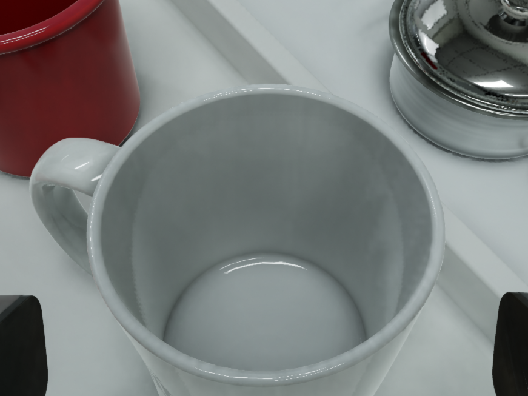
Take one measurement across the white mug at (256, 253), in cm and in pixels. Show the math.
Real size ≈ 8.0 cm
Endpoints: (128, 338), (414, 150)
Size in the image = √((414 − 128)² + (338 − 150)²) = 342 px
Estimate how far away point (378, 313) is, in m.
0.192
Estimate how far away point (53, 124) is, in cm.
22.9
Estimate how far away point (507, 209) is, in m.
0.257
